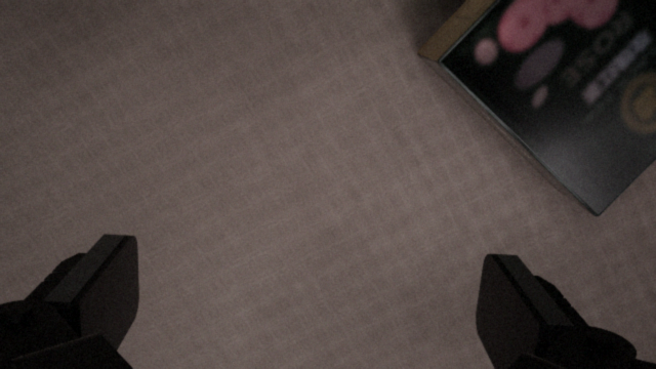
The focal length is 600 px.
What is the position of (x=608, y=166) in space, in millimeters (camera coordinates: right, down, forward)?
(107, -7, 229)

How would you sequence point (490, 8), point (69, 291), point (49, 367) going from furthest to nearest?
point (490, 8)
point (69, 291)
point (49, 367)

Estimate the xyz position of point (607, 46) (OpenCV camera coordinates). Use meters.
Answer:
(0.100, -0.049, 0.216)

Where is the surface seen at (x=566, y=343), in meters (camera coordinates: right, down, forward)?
(0.041, 0.028, 0.105)

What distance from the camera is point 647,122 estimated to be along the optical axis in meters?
0.22

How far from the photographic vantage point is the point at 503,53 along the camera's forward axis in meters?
0.21

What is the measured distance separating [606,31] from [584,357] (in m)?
0.15

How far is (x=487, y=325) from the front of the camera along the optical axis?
14.4 centimetres

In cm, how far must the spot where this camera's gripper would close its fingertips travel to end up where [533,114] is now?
11.4

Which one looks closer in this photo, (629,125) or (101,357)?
(101,357)

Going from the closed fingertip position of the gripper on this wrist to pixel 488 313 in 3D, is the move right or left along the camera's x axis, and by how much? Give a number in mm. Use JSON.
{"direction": "right", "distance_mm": 43}

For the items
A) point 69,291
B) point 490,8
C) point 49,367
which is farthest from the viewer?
point 490,8

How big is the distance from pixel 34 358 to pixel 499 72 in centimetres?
18.0

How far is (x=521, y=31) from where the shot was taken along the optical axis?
21.3 cm

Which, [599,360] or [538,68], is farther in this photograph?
[538,68]

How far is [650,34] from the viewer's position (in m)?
0.21

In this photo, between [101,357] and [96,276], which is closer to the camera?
[101,357]

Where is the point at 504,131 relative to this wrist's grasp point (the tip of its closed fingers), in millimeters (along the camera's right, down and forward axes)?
(72, -42, 76)

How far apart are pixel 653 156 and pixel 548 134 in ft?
0.14

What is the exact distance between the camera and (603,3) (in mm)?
211

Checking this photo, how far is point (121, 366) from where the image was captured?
0.08m

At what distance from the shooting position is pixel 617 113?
22.3 centimetres

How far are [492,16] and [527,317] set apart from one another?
0.13 m

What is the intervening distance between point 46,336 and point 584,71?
0.640 feet

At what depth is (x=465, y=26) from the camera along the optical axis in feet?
0.71

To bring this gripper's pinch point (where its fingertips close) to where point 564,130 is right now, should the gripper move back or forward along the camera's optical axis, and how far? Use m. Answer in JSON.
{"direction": "forward", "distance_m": 0.068}
